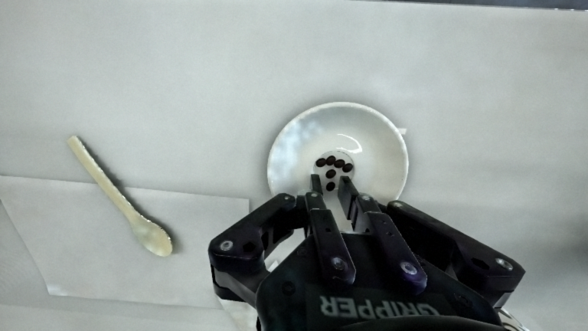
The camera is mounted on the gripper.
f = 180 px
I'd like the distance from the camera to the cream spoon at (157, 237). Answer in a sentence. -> The distance between the lens and the cream spoon at (157, 237) is 20.5 centimeters.
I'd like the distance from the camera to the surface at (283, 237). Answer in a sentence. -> The distance between the lens and the surface at (283, 237) is 11.5 centimeters.
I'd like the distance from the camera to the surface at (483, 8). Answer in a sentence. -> The distance between the lens and the surface at (483, 8) is 12.7 centimeters.
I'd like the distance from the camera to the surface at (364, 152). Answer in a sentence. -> The distance between the lens and the surface at (364, 152) is 16.0 centimeters.
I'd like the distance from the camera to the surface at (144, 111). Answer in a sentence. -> The distance between the lens and the surface at (144, 111) is 16.3 centimeters.
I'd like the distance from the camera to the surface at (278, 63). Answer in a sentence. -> The distance between the lens and the surface at (278, 63) is 14.5 centimeters.
